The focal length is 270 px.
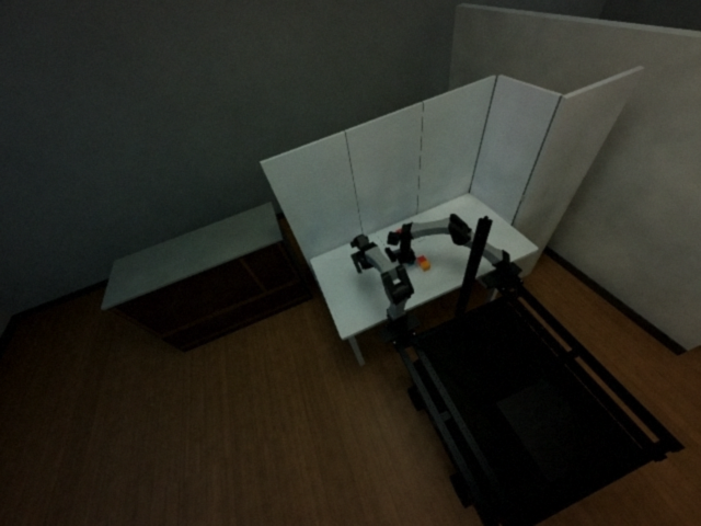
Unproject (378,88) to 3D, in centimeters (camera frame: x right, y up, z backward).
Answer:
(26.9, 168.4, -264.1)

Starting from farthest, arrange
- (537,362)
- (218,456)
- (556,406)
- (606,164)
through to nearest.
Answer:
(218,456) > (606,164) > (537,362) > (556,406)

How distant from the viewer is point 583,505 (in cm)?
140.7

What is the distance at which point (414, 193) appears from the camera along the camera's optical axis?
170.2 cm

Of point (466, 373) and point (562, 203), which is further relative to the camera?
point (562, 203)

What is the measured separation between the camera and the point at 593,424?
1014mm

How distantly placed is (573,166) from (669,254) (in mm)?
811

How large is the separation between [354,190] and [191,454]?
6.794 feet

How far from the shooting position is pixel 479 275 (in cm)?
148.6

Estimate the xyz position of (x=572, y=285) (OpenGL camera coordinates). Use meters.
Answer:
(1.734, -0.176, -2.142)

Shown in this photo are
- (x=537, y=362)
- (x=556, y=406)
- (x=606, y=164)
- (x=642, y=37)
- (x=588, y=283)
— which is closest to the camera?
(x=556, y=406)

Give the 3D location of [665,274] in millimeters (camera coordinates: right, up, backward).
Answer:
(1861, -68, -1620)

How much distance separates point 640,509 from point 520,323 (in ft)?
3.753

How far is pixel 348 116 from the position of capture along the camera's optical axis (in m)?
2.731

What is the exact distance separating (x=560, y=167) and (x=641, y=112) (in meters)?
0.524

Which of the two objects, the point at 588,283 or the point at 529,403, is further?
the point at 588,283

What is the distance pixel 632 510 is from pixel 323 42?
3555 millimetres

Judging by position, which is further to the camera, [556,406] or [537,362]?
[537,362]

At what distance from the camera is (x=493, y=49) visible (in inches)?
79.42

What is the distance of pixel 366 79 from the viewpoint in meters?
2.549

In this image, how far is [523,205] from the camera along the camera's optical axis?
152.9cm

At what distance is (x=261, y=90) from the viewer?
2319 mm

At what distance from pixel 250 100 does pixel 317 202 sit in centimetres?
153.4
